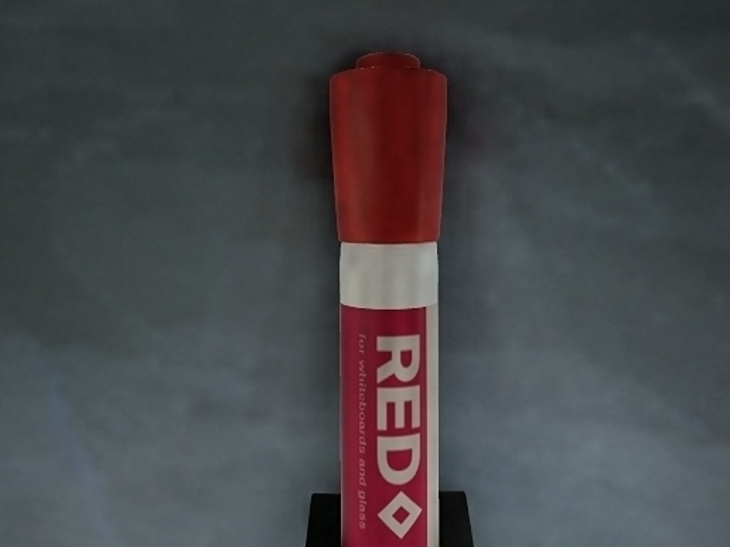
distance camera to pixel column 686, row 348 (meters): 0.108
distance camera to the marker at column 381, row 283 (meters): 0.085
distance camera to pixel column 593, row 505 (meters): 0.126
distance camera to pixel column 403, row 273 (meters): 0.085
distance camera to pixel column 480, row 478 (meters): 0.123
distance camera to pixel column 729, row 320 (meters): 0.105
